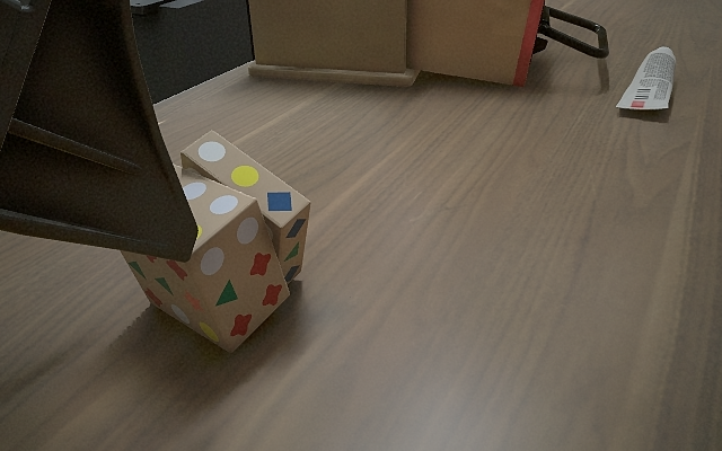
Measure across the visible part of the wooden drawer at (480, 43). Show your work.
Actual size ≈ 16.9 cm
Edges: (406, 43), (608, 43)
Size in the image = 608 − 406 = 202 px
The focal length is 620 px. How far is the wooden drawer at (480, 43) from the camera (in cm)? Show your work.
Distance = focal length × actual size ÷ size in the image = 620 × 16.9 ÷ 202 = 51.9 cm
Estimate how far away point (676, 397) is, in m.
0.231
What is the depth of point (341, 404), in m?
0.232
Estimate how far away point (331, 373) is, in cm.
24.5
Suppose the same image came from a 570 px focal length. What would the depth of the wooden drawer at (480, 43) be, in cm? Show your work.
Distance = focal length × actual size ÷ size in the image = 570 × 16.9 ÷ 202 = 47.7 cm
